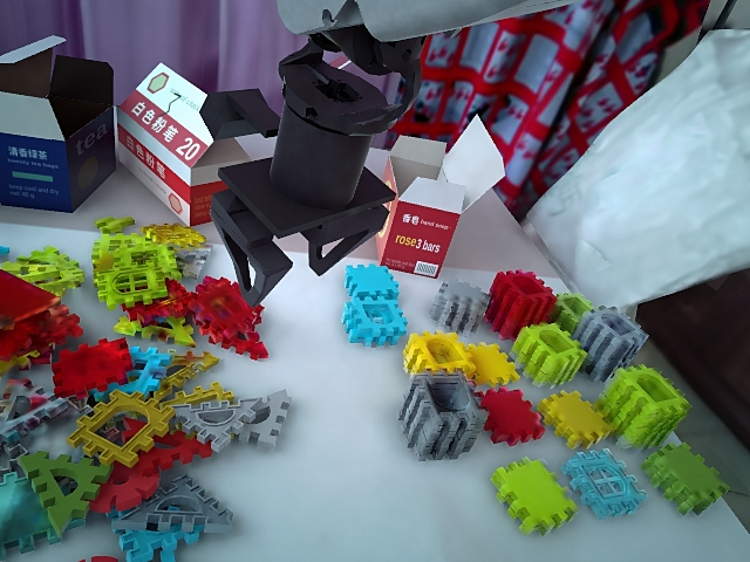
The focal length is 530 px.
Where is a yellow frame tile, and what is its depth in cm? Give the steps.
Position in the image: (121, 399)
Opposite edges: (101, 463), (141, 392)
Size in the image = √((141 - 101)² + (463 - 392)²) = 81 px
Physical size ≈ 5.5 cm
Distance = focal length × physical size / size in the image = 530 × 5.5 / 81 = 36.0 cm
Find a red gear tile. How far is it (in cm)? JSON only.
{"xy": [133, 485], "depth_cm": 31.9}
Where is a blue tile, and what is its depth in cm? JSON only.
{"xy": [154, 540], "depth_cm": 30.3}
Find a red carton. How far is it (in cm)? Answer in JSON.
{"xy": [411, 169], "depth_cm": 66.2}
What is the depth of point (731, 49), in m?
0.741
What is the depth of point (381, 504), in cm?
36.6
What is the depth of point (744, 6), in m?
1.105
